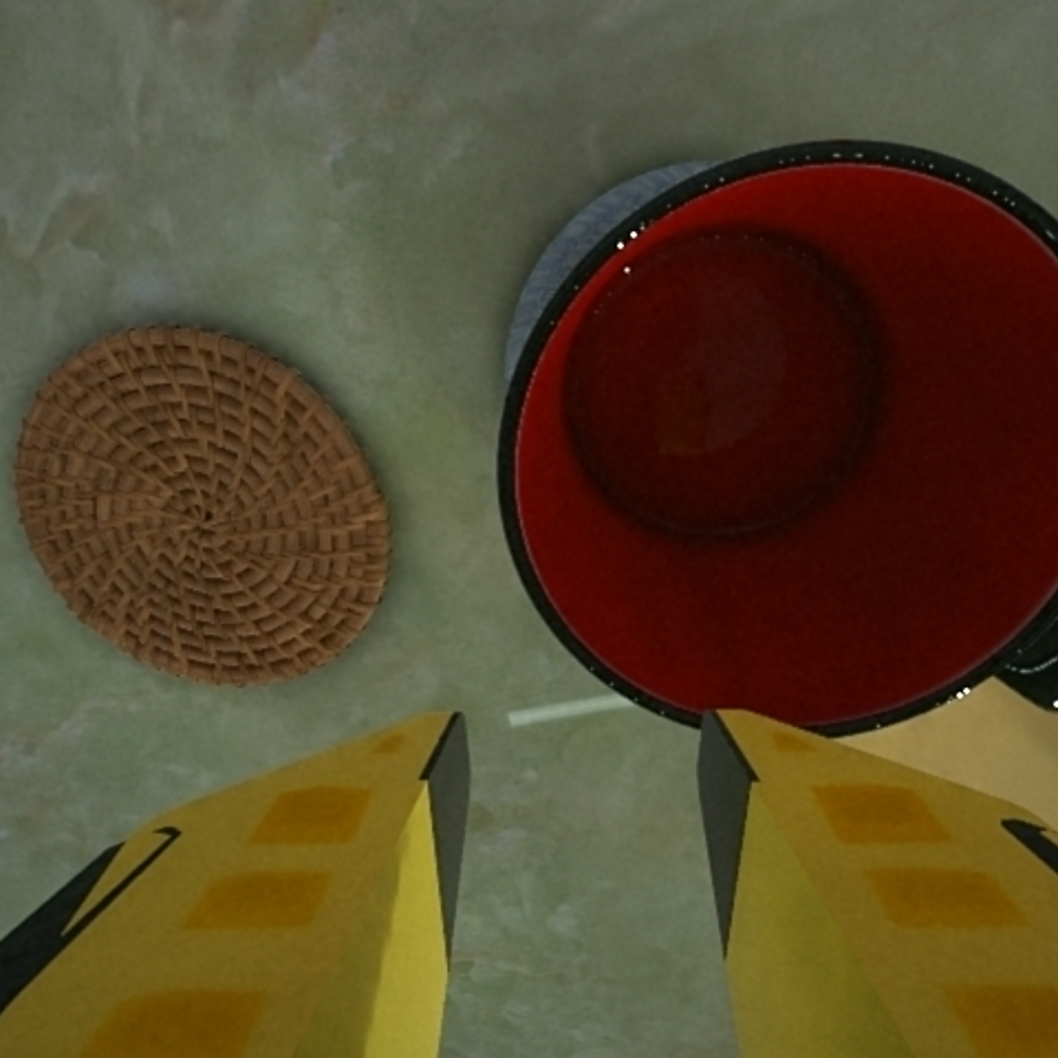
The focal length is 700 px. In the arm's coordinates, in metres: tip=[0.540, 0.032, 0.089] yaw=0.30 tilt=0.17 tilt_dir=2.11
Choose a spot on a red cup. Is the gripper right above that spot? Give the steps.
Red cup: at (935, 369)
Where the gripper would land: (590, 503)
Error right in the picture ~ 0.070 m
Error up in the picture ~ 0.040 m
Picture right, in the arm's axes = (cos(yaw), sin(yaw)) = (cos(0.30), sin(0.30)) = (0.955, 0.296)
Picture up, in the arm's axes = (-sin(yaw), cos(yaw)) = (-0.296, 0.955)
Move = error right * picture right + error up * picture up = 0.070 * (0.955, 0.296) + 0.040 * (-0.296, 0.955) = (0.055, 0.059) m
New position = tip + move = (0.540, 0.032) + (0.055, 0.059) = (0.595, 0.091) m
Distance to move = sqrt(0.055**2 + 0.059**2) = 0.081 m
Lined up (within 0.02 m)? 0.081 >= 0.02, so no
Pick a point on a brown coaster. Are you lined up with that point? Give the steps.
Brown coaster: at (155, 455)
Where the gripper would land: (590, 503)
Error right in the picture ~ -0.120 m
Error up in the picture ~ 0.013 m
Picture right, in the arm's axes = (cos(yaw), sin(yaw)) = (cos(0.30), sin(0.30)) = (0.955, 0.296)
Picture up, in the arm's axes = (-sin(yaw), cos(yaw)) = (-0.296, 0.955)
Move = error right * picture right + error up * picture up = -0.120 * (0.955, 0.296) + 0.013 * (-0.296, 0.955) = (-0.118, -0.023) m
New position = tip + move = (0.540, 0.032) + (-0.118, -0.023) = (0.422, 0.009) m
Distance to move = sqrt((-0.118)**2 + (-0.023)**2) = 0.120 m
Lined up (within 0.02 m)? 0.120 >= 0.02, so no
